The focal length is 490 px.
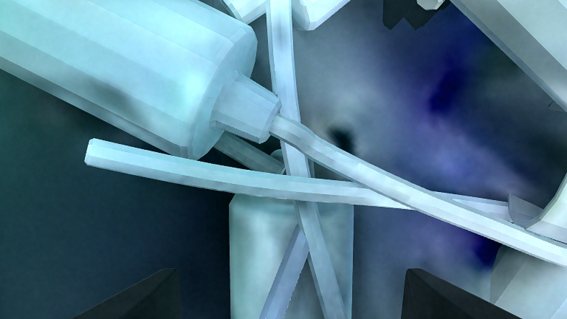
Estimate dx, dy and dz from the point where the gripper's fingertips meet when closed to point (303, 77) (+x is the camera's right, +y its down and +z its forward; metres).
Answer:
(0.003, -0.044, 0.005)

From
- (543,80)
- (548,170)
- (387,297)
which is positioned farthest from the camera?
(387,297)

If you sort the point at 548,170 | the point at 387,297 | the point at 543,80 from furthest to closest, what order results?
the point at 387,297 > the point at 548,170 > the point at 543,80

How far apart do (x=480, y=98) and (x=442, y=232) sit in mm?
32

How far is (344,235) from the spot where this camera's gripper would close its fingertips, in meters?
0.016

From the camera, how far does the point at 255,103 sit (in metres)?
0.082

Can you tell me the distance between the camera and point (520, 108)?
0.327 ft

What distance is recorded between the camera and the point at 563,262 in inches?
3.59

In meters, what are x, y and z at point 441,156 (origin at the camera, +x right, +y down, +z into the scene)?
(0.032, -0.001, 0.101)

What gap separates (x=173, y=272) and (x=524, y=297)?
0.075 metres

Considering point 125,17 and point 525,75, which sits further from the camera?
point 525,75

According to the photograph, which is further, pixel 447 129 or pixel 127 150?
pixel 447 129

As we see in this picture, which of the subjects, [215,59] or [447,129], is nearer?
[215,59]

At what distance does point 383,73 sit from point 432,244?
0.134 ft

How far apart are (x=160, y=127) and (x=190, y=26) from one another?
0.65 inches

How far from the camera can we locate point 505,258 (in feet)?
0.365

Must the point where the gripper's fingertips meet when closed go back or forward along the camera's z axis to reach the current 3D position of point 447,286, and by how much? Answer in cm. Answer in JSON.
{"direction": "back", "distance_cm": 1.7}

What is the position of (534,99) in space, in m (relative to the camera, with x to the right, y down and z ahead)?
(0.051, -0.012, 0.099)

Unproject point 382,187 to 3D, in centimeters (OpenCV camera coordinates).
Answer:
(1.7, 0.5, 8.7)

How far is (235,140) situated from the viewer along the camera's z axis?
0.096 m

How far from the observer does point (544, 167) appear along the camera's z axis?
0.096m

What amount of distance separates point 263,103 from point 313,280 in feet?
0.119

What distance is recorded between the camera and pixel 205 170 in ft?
0.252

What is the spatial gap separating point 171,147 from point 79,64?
0.062 ft

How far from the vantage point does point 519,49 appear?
6.6 cm

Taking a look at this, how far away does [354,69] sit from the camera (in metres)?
0.106

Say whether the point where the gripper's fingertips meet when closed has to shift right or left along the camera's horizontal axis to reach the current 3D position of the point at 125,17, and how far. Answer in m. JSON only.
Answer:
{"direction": "left", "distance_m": 0.026}
